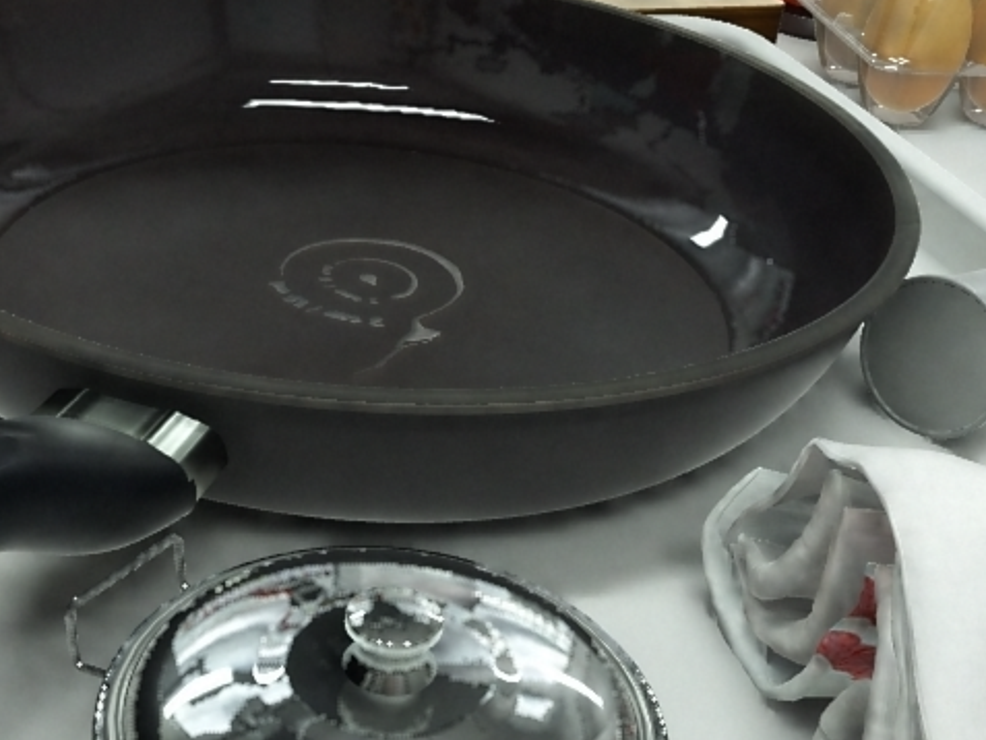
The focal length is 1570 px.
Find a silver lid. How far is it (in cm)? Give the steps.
Pixel: (323, 674)
Endpoints: (103, 738), (654, 738)
Size in pixels = 654 - 103 = 551 px
Real size ~ 9.4 cm
Distance = focal length * real size / size in pixels = 1570 * 9.4 / 551 = 26.8 cm
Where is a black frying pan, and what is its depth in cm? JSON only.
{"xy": [1, 170], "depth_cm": 50.6}
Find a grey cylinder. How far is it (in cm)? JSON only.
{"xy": [935, 346], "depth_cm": 43.7}
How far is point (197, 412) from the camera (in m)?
0.333
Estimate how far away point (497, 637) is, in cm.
27.8
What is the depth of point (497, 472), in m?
0.349
